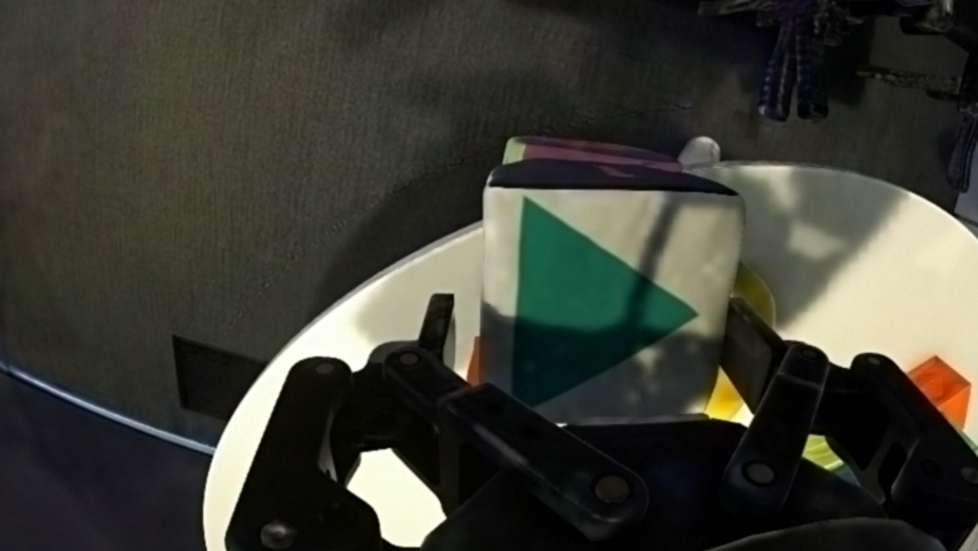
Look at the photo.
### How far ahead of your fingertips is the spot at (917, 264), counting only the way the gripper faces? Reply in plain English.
The spot at (917, 264) is 0.135 m ahead.

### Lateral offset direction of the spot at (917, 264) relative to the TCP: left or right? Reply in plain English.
Confirmed: right.

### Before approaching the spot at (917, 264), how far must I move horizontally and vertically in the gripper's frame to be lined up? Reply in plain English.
It's 0.299 m right and 0.040 m down in the gripper's frame.

